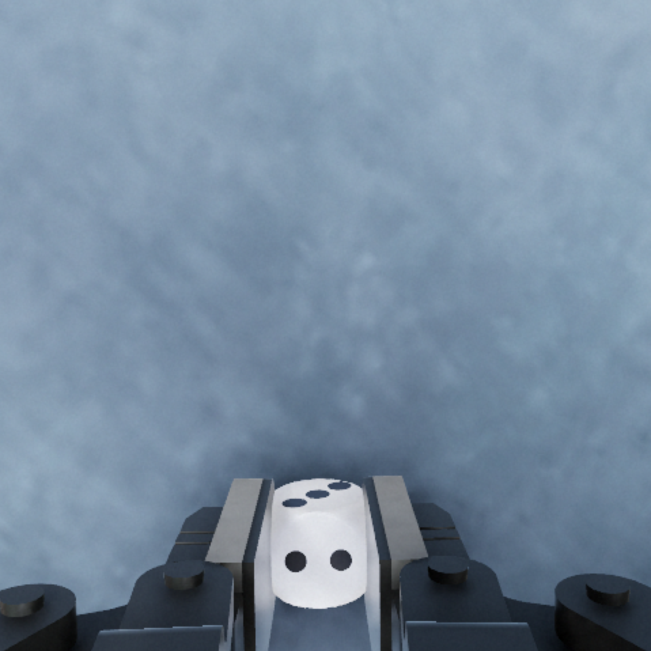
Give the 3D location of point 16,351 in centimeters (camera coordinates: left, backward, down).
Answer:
(5.7, -16.2, 0.4)

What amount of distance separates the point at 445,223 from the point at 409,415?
3.6 centimetres

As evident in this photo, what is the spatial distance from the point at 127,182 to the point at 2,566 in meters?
0.076

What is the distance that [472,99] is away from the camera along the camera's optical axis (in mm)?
155

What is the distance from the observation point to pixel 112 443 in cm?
16.4

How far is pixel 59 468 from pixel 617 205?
11.4 centimetres

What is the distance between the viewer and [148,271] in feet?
0.523

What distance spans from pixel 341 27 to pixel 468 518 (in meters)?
0.094

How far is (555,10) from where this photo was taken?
0.500 ft

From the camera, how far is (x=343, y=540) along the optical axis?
0.481 feet

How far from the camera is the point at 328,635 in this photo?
17.1 centimetres

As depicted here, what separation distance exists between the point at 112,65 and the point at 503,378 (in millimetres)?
92

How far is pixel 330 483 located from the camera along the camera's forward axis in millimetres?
159

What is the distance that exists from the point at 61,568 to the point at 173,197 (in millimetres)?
73

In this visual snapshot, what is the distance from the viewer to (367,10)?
152 mm

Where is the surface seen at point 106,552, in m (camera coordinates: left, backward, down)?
(0.041, -0.168, 0.042)

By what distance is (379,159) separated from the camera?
157 millimetres

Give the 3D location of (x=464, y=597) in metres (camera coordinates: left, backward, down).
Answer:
(-0.016, -0.106, 0.032)
